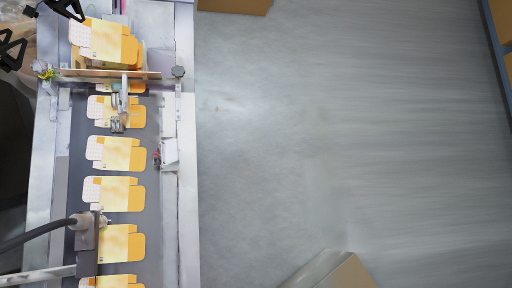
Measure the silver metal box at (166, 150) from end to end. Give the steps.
True size ≈ 11.6 cm
Opposite edges: (166, 137), (166, 170)
Size in the image = 170 − 137 = 33 px
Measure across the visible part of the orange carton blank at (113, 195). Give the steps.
True size ≈ 12.2 cm
Opposite edges: (113, 176), (113, 211)
Size in the image = 211 − 176 = 35 px
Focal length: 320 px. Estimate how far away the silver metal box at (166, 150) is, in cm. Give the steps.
Distance from the camera = focal length × true size / size in the image = 320 × 11.6 / 33 = 112.5 cm
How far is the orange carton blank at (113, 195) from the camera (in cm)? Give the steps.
Distance from the camera = focal length × true size / size in the image = 320 × 12.2 / 35 = 111.5 cm
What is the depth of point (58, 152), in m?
1.10
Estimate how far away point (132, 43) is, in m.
1.06
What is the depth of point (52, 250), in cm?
101.5
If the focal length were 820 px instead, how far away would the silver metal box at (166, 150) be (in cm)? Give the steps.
Distance from the camera = focal length × true size / size in the image = 820 × 11.6 / 33 = 288.2 cm
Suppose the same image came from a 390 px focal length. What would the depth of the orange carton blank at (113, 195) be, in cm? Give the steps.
Distance from the camera = focal length × true size / size in the image = 390 × 12.2 / 35 = 135.9 cm
